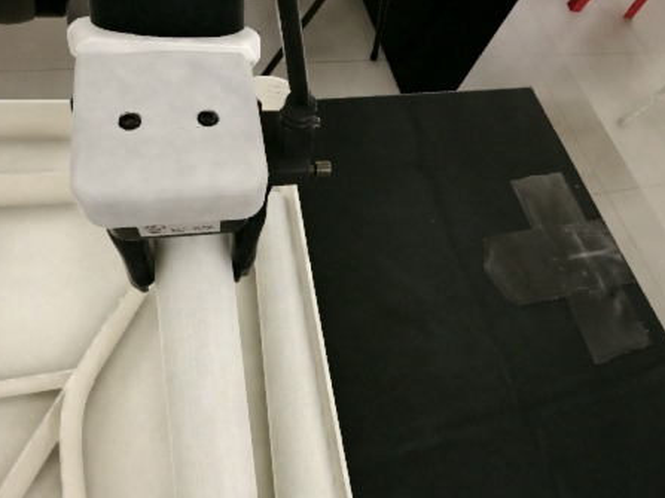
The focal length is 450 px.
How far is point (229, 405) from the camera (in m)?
0.197
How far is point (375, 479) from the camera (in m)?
0.279
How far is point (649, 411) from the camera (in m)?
0.338
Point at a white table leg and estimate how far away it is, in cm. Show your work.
Location: (228, 452)
Edges: (165, 390), (245, 382)
Size in the image = sqrt((245 - 165)^2 + (390 - 382)^2) = 80 px
Physical size ≈ 3.5 cm
Depth = focal length * physical size / size in the image = 450 * 3.5 / 80 = 19.7 cm
